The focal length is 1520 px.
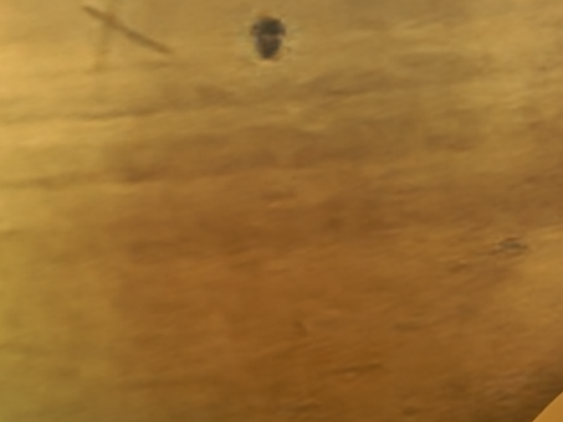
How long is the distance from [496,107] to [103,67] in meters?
0.059

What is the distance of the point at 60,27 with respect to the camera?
225 mm

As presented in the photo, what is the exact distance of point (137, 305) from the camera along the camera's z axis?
22.3 cm

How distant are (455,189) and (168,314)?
4.6cm

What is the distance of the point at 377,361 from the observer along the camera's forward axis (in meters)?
0.225

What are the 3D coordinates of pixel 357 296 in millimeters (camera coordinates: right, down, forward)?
(11, 13, 225)

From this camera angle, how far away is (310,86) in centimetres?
22.7

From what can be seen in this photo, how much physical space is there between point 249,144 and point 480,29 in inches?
1.52

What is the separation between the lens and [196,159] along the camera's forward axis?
22.5cm

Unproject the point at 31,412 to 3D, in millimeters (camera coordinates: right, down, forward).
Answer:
(-37, 30, 220)

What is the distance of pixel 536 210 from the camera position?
8.99 inches

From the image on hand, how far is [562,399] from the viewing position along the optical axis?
17.4 centimetres

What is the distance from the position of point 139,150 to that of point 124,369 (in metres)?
0.032

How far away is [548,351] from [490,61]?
0.144ft

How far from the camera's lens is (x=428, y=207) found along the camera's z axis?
22.7 centimetres

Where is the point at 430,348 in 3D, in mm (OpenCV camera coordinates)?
(22, 20, 226)

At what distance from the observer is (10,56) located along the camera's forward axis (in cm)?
22.4

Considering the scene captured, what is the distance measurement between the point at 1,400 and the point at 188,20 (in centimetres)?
6.3
